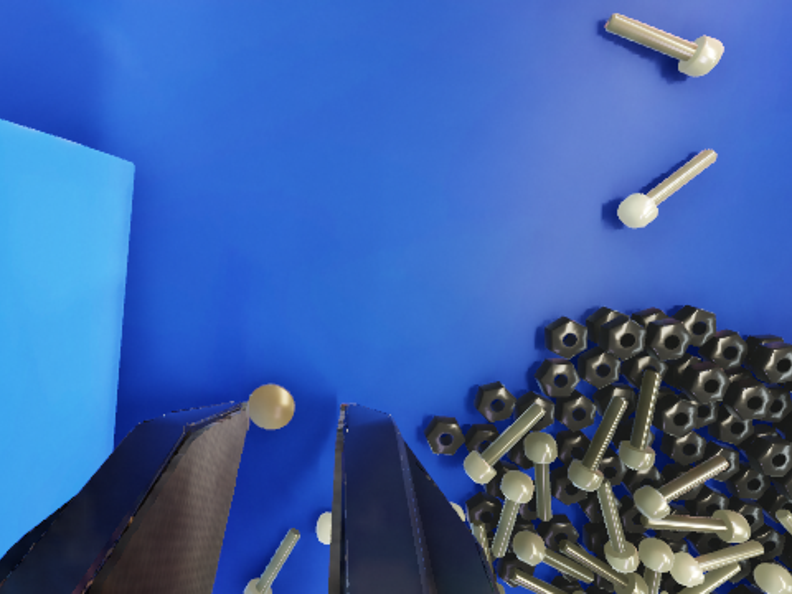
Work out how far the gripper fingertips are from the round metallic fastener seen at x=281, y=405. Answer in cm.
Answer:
Approximately 0.7 centimetres.
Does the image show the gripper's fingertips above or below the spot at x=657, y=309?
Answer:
In the image, the gripper's fingertips are below the spot at x=657, y=309.
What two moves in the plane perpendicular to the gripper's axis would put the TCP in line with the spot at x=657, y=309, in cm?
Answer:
Go 7.4 centimetres right and 2.0 centimetres up.
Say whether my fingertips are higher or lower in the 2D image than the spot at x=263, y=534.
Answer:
The fingertips are higher in the 2D image.
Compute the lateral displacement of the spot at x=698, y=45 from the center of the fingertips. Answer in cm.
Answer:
For the spot at x=698, y=45: 7.3 centimetres right.
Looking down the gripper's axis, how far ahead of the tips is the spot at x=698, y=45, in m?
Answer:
Something like 0.009 metres.
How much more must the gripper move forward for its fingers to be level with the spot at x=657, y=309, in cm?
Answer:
0.8 centimetres or so.
